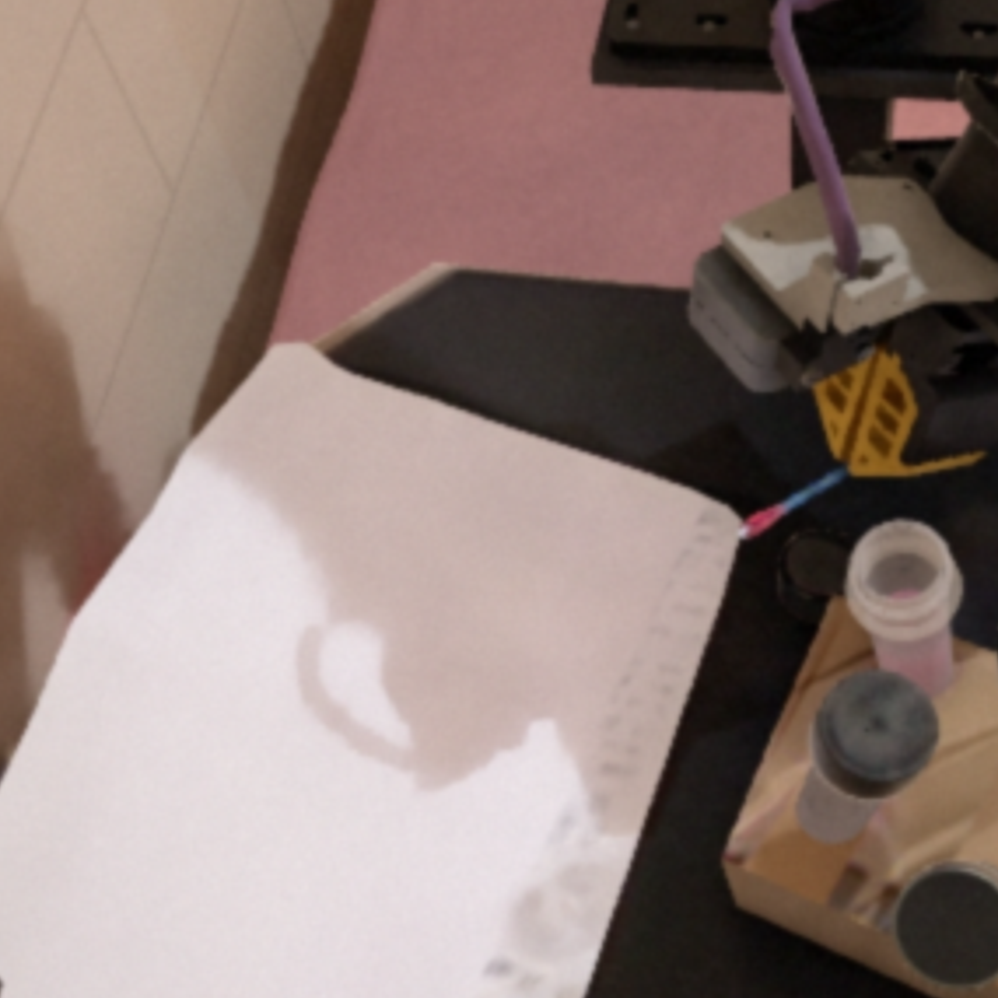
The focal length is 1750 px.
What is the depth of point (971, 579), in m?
0.646
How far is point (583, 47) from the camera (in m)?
1.147
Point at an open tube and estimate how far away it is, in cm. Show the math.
Pixel: (901, 558)
Opposite edges: (850, 611), (955, 611)
Size in the image = 955 - 850 = 105 px
Physical size ≈ 2.8 cm
Depth = focal length · physical size / size in the image = 1750 · 2.8 / 105 = 46.7 cm
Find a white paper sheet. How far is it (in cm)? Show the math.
Pixel: (421, 758)
Opposite edges: (52, 671), (621, 885)
Size in the image = √((621 - 52)² + (885 - 671)²) = 608 px
Physical size ≈ 24.8 cm
Depth = focal length · physical size / size in the image = 1750 · 24.8 / 608 = 71.4 cm
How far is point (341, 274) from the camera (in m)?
1.113
